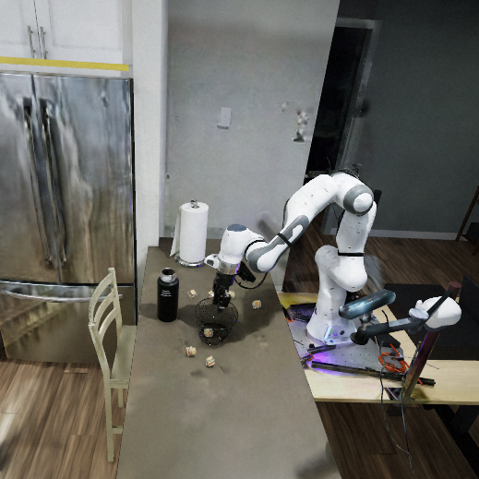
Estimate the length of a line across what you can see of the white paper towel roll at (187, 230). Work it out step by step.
True size ≈ 16.8 cm
Edges: (175, 228), (206, 234)
Apparent size = √((206 - 175)² + (234 - 228)²) = 32 px
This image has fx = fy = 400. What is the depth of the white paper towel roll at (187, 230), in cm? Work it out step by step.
Distance = focal length × true size / apparent size = 400 × 16.8 / 32 = 210.0 cm
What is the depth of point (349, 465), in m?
2.18
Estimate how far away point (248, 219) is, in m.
2.97
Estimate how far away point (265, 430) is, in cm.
128.6
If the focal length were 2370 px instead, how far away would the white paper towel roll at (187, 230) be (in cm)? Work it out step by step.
Distance = focal length × true size / apparent size = 2370 × 16.8 / 32 = 1244.2 cm
